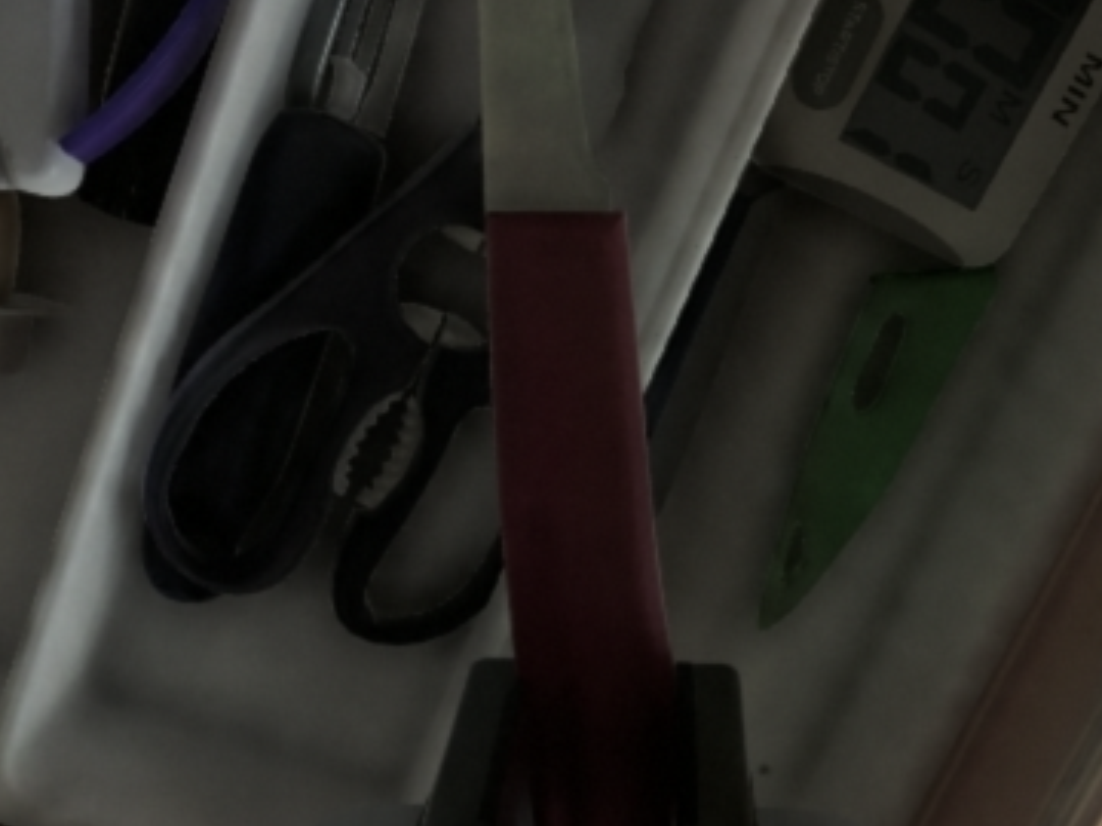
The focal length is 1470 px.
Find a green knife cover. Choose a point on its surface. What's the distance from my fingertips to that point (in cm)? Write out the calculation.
Where the fingertips would meet: at (606, 738), depth ≈ 16.6 cm
Green knife cover: at (840, 451), depth ≈ 34.2 cm
Ahead = object depth − fingertip depth = 34.2 − 16.6 = 17.6 cm
Right of the fingertips ≈ 4.6 cm
Down from the fingertips ≈ -4.2 cm
Distance = √(ahead² + right² + down²) = √(17.6² + 4.6² + (-4.2)²) = 18.7 cm
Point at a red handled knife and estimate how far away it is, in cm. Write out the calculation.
Location: (577, 350)
Edges: (490, 326), (633, 310)
Apparent size = √((633 − 490)² + (326 − 310)²) = 144 px
Real size ≈ 1.4 cm
Distance from the camera = focal length × real size / apparent size = 1470 × 1.4 / 144 = 14.3 cm
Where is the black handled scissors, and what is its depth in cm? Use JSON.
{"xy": [448, 185], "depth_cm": 29.9}
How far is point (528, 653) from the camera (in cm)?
15.4
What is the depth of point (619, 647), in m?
0.15
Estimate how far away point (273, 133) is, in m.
0.30
